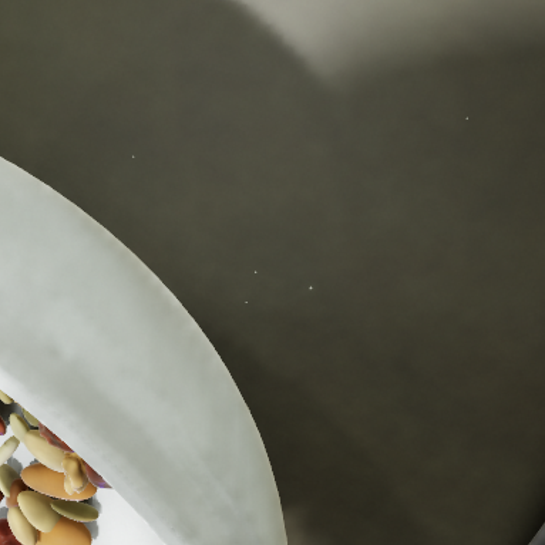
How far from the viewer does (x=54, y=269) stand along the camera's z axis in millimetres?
60

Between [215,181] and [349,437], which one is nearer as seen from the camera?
[215,181]

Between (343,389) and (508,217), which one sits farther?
(343,389)

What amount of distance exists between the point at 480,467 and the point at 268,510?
0.296 ft

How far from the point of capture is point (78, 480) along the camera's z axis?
4.81 inches

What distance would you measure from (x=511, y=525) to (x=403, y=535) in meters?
0.029

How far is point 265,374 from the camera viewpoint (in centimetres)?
14.4

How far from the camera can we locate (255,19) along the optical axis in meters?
0.105

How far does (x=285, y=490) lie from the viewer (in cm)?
16.3

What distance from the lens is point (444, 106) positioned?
4.24 inches

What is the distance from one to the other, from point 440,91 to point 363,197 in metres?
0.024

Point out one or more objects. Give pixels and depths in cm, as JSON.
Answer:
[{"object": "almond", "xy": [69, 542], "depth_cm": 13.4}, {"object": "cranberry", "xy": [30, 511], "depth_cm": 13.2}]

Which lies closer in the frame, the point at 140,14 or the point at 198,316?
the point at 140,14

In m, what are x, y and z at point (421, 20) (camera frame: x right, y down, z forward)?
(0.026, -0.044, 0.102)

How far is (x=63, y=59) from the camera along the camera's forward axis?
114 millimetres

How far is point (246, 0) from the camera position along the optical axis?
104mm

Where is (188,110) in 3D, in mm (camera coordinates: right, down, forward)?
(-17, -33, 115)

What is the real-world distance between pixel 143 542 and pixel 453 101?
0.120 meters
